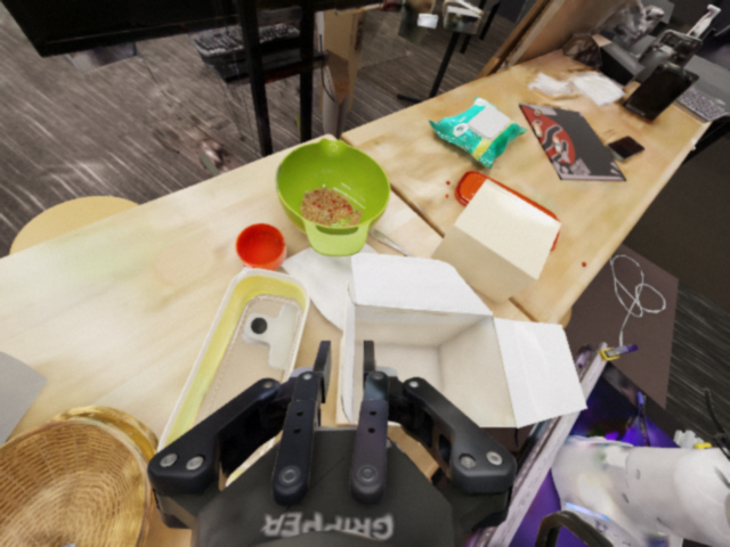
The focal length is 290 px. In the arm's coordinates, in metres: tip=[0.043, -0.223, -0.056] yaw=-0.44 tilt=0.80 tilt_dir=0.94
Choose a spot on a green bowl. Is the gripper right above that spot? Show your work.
Green bowl: pixel (334, 166)
Where the gripper would land: (344, 358)
Gap right in the picture ≈ -0.009 m
Gap up in the picture ≈ 0.390 m
Picture right, in the arm's axes = (cos(yaw), sin(yaw)) = (cos(-0.44), sin(-0.44)) = (0.905, -0.426)
Picture up, in the arm's axes = (-sin(yaw), cos(yaw)) = (0.426, 0.905)
Move = gap right · picture right + gap up · picture up = -0.009 · (0.905, -0.426) + 0.390 · (0.426, 0.905) = (0.158, 0.357) m
Goal = tip + move = (0.043, -0.223) + (0.158, 0.357) = (0.201, 0.134) m
Distance to move = √(0.158² + 0.357²) = 0.390 m
Lined up (within 0.02 m)? 0.390 ≥ 0.02, so no
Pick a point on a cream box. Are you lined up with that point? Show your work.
Cream box: pixel (492, 252)
Where the gripper would land: (344, 358)
Gap right in the picture ≈ 0.239 m
Gap up in the picture ≈ 0.197 m
Picture right, in the arm's axes = (cos(yaw), sin(yaw)) = (cos(-0.44), sin(-0.44)) = (0.905, -0.426)
Picture up, in the arm's axes = (-sin(yaw), cos(yaw)) = (0.426, 0.905)
Move = gap right · picture right + gap up · picture up = 0.239 · (0.905, -0.426) + 0.197 · (0.426, 0.905) = (0.300, 0.076) m
Goal = tip + move = (0.043, -0.223) + (0.300, 0.076) = (0.343, -0.147) m
Distance to move = √(0.300² + 0.076²) = 0.309 m
Lined up (within 0.02 m)? 0.309 ≥ 0.02, so no
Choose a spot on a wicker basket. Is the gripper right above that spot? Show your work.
Wicker basket: pixel (122, 467)
Where the gripper would land: (344, 358)
Gap right in the picture ≈ -0.202 m
Gap up in the picture ≈ -0.078 m
Picture right, in the arm's axes = (cos(yaw), sin(yaw)) = (cos(-0.44), sin(-0.44)) = (0.905, -0.426)
Picture up, in the arm's axes = (-sin(yaw), cos(yaw)) = (0.426, 0.905)
Move = gap right · picture right + gap up · picture up = -0.202 · (0.905, -0.426) + (-0.078) · (0.426, 0.905) = (-0.216, 0.015) m
Goal = tip + move = (0.043, -0.223) + (-0.216, 0.015) = (-0.173, -0.208) m
Distance to move = √((-0.216)² + 0.015²) = 0.217 m
Lined up (within 0.02 m)? 0.217 ≥ 0.02, so no
